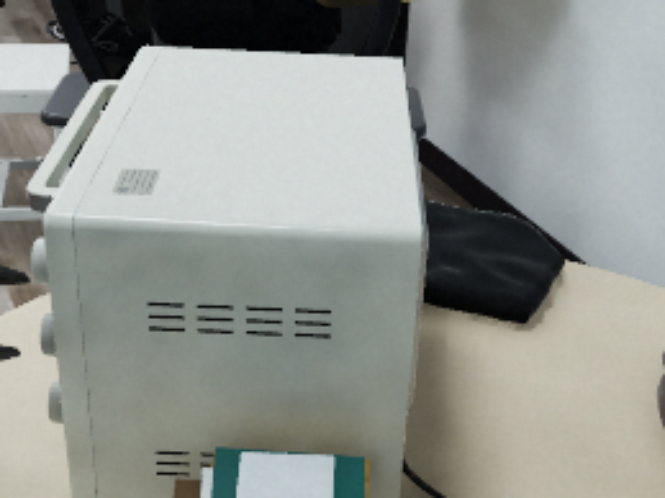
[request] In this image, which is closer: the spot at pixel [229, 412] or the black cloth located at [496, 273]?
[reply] spot at pixel [229, 412]
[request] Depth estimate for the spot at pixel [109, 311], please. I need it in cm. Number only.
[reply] 80.6
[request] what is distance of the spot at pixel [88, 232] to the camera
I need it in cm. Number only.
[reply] 77.9
